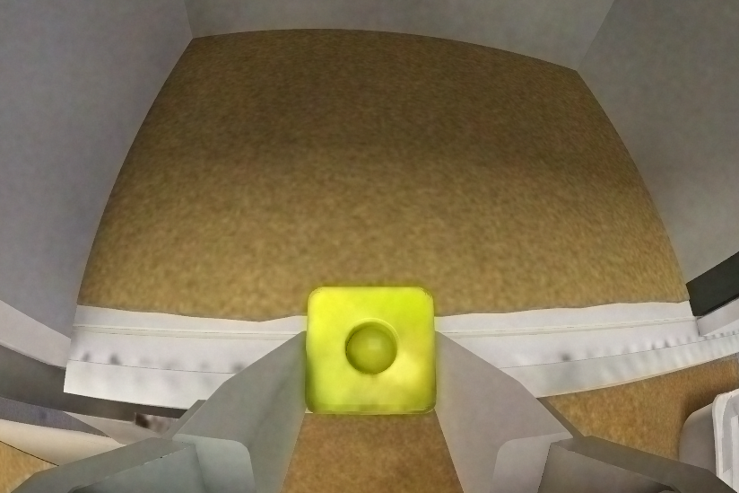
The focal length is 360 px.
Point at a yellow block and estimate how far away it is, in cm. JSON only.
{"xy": [394, 327], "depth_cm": 9.2}
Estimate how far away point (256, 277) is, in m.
0.194
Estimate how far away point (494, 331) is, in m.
0.195
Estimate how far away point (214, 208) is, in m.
0.209
